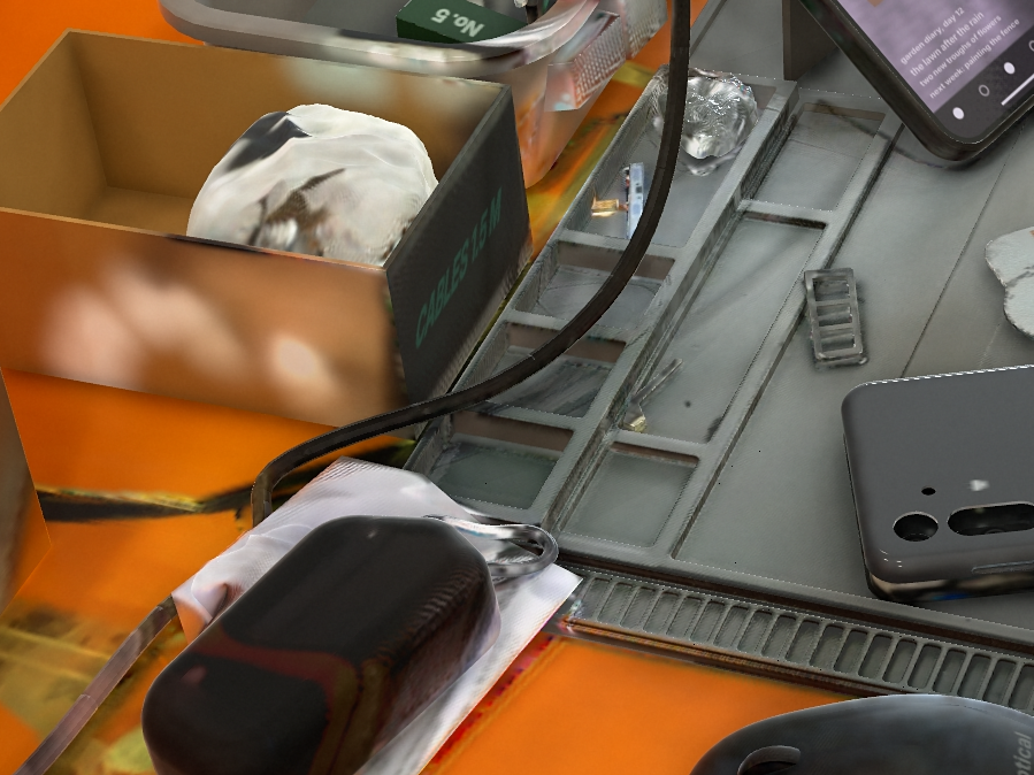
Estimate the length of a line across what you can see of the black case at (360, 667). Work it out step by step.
Real size ≈ 5.4 cm
Edge pixels: (269, 570), (411, 721)
Size in pixels = √((411 − 269)² + (721 − 570)²) = 207 px
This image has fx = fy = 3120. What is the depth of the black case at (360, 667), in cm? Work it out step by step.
Distance = focal length × real size / size in pixels = 3120 × 5.4 / 207 = 81.4 cm
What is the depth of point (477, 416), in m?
0.88
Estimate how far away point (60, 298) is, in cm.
91.2
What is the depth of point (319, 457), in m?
0.88
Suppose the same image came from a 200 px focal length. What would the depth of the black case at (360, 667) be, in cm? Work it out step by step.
Distance = focal length × real size / size in pixels = 200 × 5.4 / 207 = 5.2 cm
